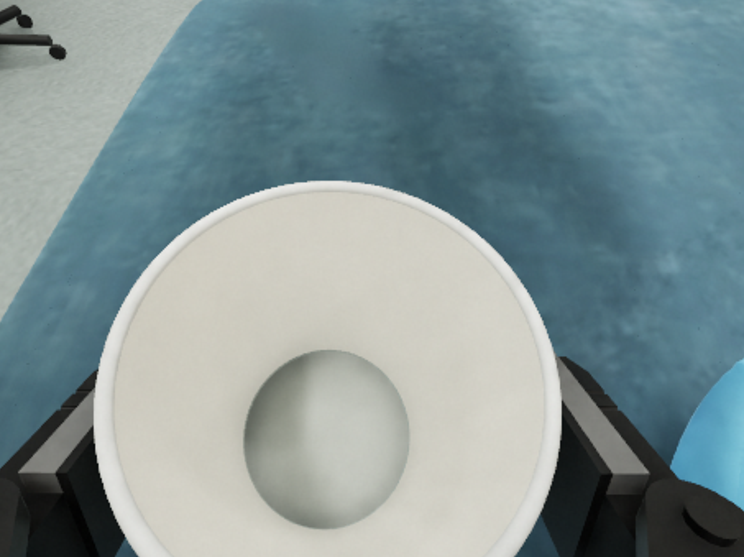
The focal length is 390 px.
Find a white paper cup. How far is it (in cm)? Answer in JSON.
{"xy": [288, 503], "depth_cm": 11.5}
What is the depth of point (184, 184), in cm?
19.9
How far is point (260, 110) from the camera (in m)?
0.230
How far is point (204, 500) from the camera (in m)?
0.073
